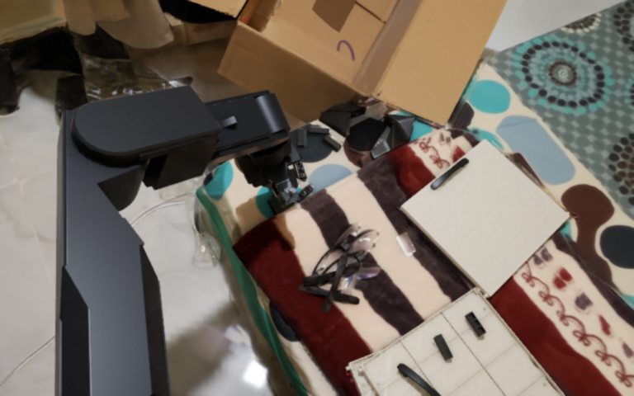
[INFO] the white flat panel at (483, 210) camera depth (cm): 105.9
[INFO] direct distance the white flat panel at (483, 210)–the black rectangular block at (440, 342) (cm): 30.1
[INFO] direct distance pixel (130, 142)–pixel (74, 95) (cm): 102.3
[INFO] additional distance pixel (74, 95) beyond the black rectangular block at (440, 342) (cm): 52.7
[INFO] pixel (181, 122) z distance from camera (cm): 61.1
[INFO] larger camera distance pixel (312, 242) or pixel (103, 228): pixel (312, 242)
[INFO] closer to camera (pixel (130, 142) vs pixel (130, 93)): pixel (130, 142)
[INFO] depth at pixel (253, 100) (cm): 73.7
